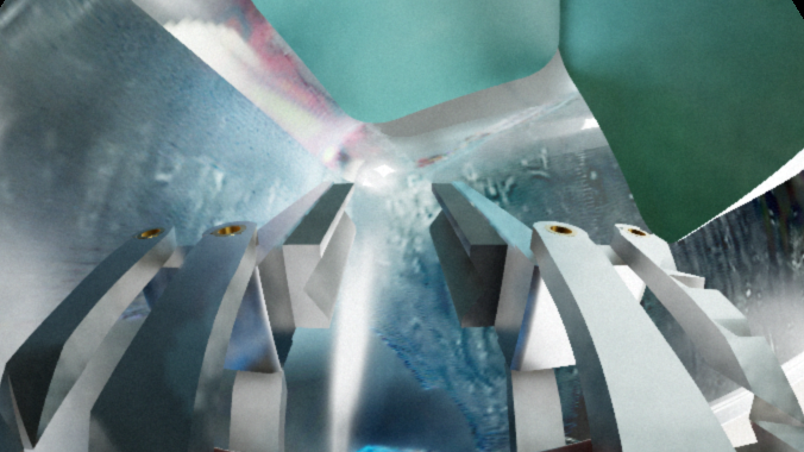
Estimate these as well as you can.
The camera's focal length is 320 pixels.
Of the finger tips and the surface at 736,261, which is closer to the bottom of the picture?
the surface at 736,261

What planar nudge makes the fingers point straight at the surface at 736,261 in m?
0.262 m to the right, 0.033 m down

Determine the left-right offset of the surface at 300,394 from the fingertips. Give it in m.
0.059 m to the left

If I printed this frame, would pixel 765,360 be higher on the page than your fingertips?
no

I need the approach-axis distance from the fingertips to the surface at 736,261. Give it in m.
around 0.012 m

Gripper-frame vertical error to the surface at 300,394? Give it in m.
0.122 m down

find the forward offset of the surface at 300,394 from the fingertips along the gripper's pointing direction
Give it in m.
around 0.019 m

